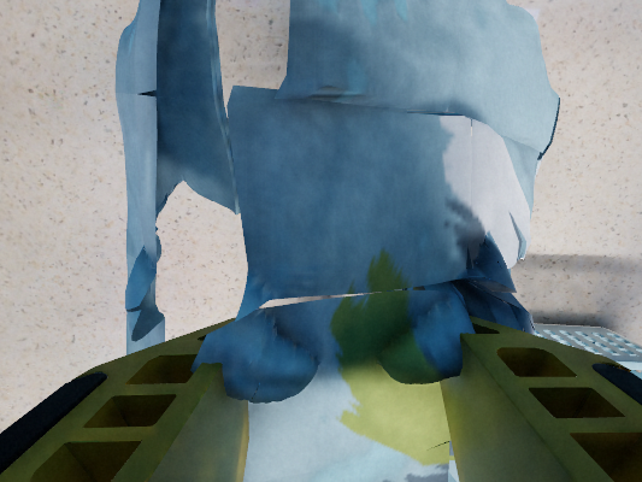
Subtracting the depth of the surface at (x=233, y=181) from that of the surface at (x=89, y=237) gives 19.4 centimeters.
Subtracting the depth of the surface at (x=311, y=174) from that of the surface at (x=459, y=286) gives 2.3 centimeters.
Subtracting the depth of the surface at (x=153, y=156) from that of the surface at (x=49, y=376) gives 26.1 centimeters.
The surface at (x=459, y=286) lies at a distance from the surface at (x=311, y=174) of about 5.5 centimeters.
The surface at (x=180, y=362) has a depth from the camera of 7.8 centimeters.
